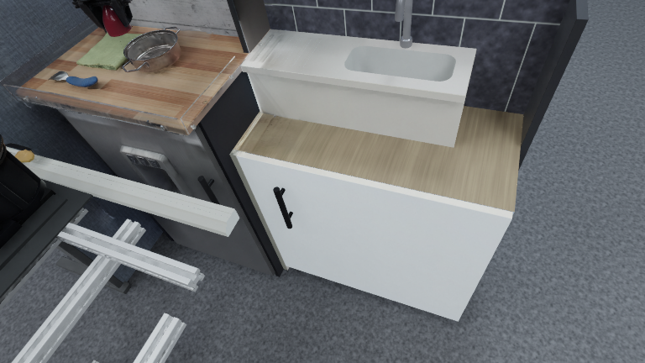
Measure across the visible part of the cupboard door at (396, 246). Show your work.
True size ≈ 45.8 cm
Opposite edges: (263, 217), (487, 267)
Apparent size = √((487 − 263)² + (267 − 217)²) = 230 px
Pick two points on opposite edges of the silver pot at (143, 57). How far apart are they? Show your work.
True size ≈ 9.9 cm
Opposite edges: (123, 51), (180, 48)
Apparent size = √((180 − 123)² + (51 − 48)²) = 57 px
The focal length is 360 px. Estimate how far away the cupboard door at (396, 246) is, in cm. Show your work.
Depth = focal length × true size / apparent size = 360 × 45.8 / 230 = 71.7 cm
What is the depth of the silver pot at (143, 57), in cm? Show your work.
Depth = focal length × true size / apparent size = 360 × 9.9 / 57 = 62.5 cm
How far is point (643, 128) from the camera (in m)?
1.194
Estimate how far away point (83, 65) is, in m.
0.692
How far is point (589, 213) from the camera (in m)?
1.029
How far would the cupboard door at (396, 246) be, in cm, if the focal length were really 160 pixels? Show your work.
Depth = focal length × true size / apparent size = 160 × 45.8 / 230 = 31.9 cm
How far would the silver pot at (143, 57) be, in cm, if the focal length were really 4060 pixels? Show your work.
Depth = focal length × true size / apparent size = 4060 × 9.9 / 57 = 705.2 cm
